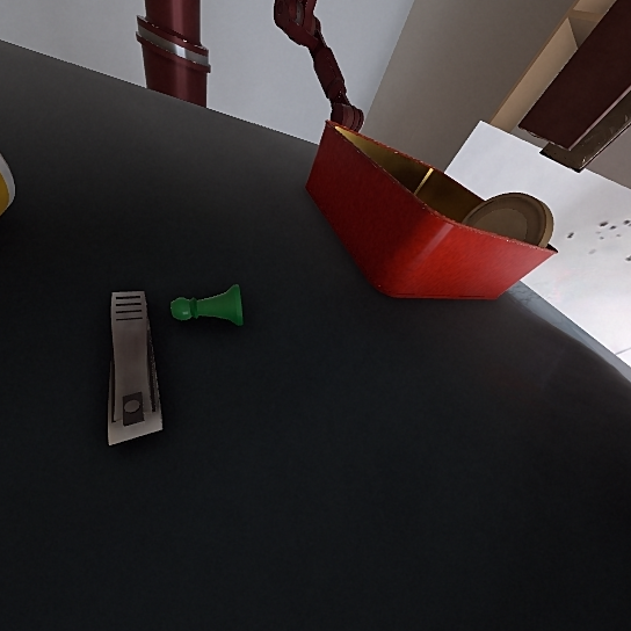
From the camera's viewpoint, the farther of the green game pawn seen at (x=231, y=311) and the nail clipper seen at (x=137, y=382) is the green game pawn.
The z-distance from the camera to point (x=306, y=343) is 10.7 centimeters.
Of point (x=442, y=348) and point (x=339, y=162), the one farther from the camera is point (x=339, y=162).
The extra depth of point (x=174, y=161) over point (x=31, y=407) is 12.5 centimeters.
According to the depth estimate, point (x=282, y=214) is 19.0 centimeters from the camera.
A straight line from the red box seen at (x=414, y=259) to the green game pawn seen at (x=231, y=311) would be 11.4 centimeters long.
